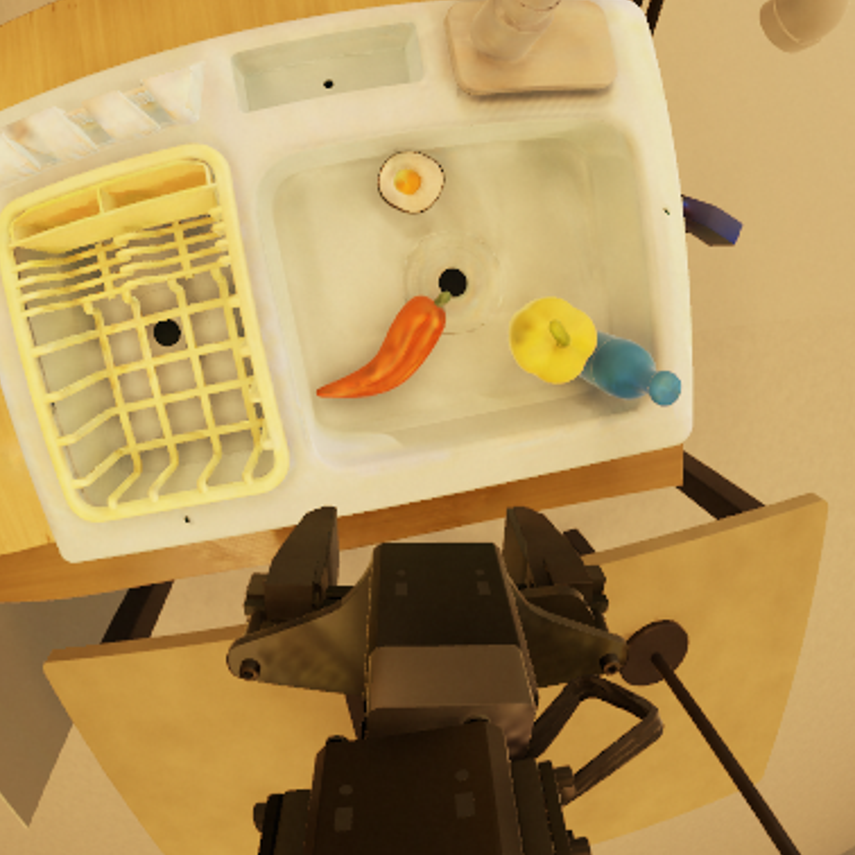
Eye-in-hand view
Find the left/right offset of the red chili pepper seen at 406,349 relative to the tips of the gripper. Measure in cm. Just the number. Use signs: + is right.
-0.3
Find the left/right offset of the yellow dish rack seen at 118,211 relative to the tips of the gripper. Measure in cm. Just the number. Count right as positive.
-14.4
Find the left/right offset of the yellow bell pepper seen at 543,338 relative to the tips of the gripper. Measure in cm. Just the number. Count right as positive.
+6.8
Find the left/right offset of the blue bottle seen at 614,363 relative to the tips of the gripper. Measure in cm. Just the number. Count right as positive.
+10.7
Find the left/right offset of the toy faucet seen at 521,14 relative to the tips of the gripper. Measure in cm. Just the number. Use signs: + is right.
+4.2
